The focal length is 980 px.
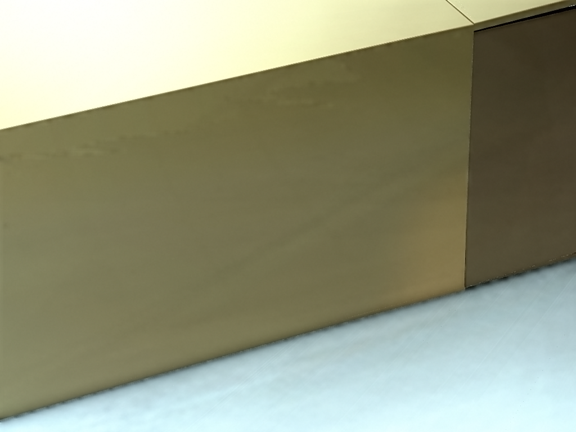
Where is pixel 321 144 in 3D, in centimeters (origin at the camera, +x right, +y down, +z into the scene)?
(1.1, -2.3, 31.7)

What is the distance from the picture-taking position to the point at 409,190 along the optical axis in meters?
0.34

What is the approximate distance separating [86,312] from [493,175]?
14.8cm

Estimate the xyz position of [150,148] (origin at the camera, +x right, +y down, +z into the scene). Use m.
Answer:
(-0.042, -0.020, 0.298)

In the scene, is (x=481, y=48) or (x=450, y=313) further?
(x=450, y=313)

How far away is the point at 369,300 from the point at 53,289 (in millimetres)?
114

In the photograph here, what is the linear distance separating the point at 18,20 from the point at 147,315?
0.368 feet

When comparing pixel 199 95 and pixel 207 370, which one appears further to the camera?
pixel 207 370

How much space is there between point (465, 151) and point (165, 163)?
0.343 feet

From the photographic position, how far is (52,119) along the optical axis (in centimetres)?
28.2

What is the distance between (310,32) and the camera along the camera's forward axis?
1.036ft

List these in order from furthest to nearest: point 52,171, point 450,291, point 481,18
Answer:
point 450,291
point 481,18
point 52,171

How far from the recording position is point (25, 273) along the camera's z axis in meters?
0.31

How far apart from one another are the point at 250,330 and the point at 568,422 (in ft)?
0.37

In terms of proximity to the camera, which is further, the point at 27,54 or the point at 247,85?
the point at 27,54

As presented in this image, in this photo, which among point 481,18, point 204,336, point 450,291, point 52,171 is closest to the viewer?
point 52,171

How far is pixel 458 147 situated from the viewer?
33.4cm

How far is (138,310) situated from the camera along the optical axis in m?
0.33

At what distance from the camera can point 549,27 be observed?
32.1 cm

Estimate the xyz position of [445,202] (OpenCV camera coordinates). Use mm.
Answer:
(56, -5, 345)

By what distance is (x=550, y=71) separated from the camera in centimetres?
33.0

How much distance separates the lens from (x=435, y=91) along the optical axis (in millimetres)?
320

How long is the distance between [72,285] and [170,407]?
55 mm
